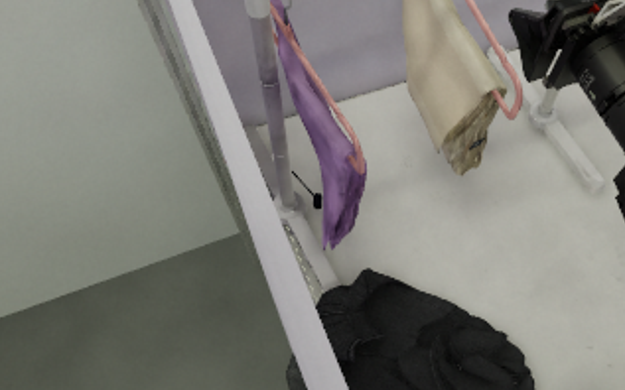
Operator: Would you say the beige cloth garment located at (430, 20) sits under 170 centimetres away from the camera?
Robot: yes
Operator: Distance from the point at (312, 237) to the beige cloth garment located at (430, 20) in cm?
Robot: Around 41.8 centimetres, point to point.
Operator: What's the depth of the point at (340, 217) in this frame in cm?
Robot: It's 81.4 centimetres away.
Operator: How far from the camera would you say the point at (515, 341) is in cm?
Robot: Maybe 92.8 centimetres.
